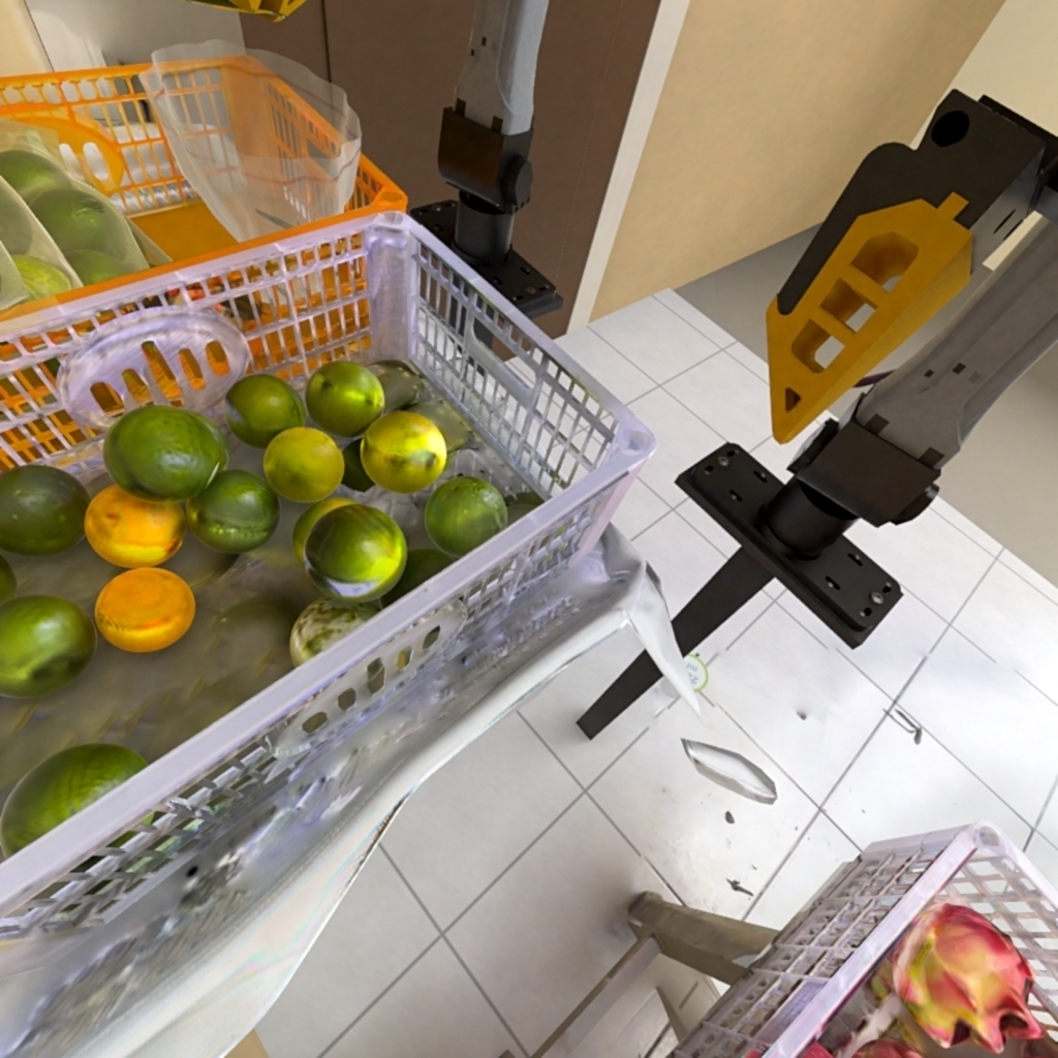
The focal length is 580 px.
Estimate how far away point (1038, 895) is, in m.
0.463
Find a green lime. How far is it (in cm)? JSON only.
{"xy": [341, 397], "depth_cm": 43.7}
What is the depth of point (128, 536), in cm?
36.0
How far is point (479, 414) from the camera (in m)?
0.501
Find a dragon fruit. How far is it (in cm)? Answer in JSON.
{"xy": [950, 986], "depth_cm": 45.2}
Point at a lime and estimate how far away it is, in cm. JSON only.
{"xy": [143, 458], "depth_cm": 33.3}
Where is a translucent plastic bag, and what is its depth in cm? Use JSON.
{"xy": [285, 163], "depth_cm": 40.4}
